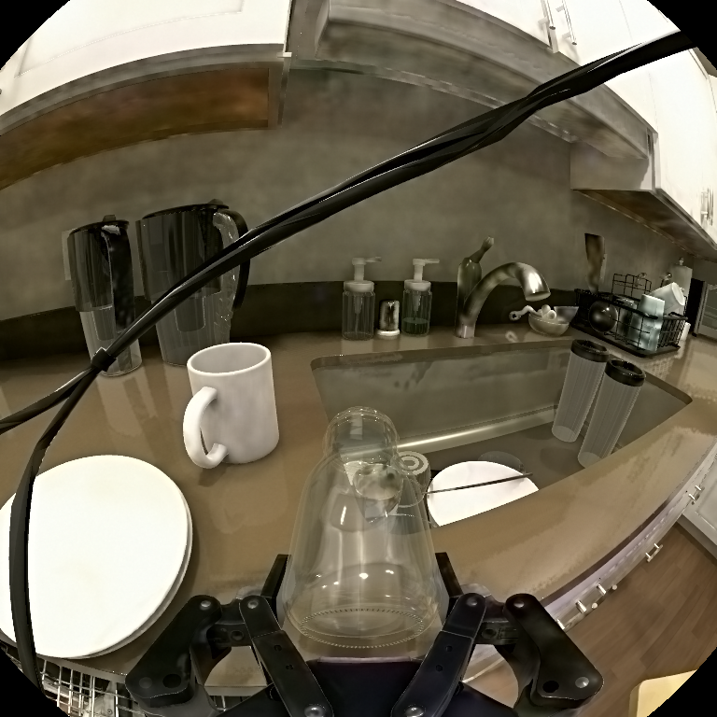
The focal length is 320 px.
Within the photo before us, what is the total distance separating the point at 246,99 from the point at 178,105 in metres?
0.118

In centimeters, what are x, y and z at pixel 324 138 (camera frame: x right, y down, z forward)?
(-7.0, -45.5, 54.5)

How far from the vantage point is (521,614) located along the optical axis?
78mm

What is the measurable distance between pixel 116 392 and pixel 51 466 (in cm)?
18.4

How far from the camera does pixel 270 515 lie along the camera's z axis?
227mm

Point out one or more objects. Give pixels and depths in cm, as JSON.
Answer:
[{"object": "soap dispenser", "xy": [412, 305], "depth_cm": 65.5}, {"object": "white mug", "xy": [246, 379], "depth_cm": 25.8}, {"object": "tall clear container", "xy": [611, 423], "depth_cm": 49.7}, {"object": "pitcher", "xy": [99, 316], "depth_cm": 39.3}, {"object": "dish rack", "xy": [607, 324], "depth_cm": 69.2}]

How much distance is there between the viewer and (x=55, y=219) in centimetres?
42.8

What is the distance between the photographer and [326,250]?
2.096 ft

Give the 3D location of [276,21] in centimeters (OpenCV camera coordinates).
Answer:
(-9.5, -39.2, 20.8)

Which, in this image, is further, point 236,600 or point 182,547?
point 182,547

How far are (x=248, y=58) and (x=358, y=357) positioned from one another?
0.503 meters

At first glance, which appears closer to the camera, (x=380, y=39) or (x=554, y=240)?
(x=380, y=39)

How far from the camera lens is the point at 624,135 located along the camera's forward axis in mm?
392

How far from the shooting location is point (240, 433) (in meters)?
0.270

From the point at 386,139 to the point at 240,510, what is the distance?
0.711 meters

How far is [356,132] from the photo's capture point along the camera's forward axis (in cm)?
55.3

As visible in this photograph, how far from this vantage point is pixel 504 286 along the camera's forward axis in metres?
0.772
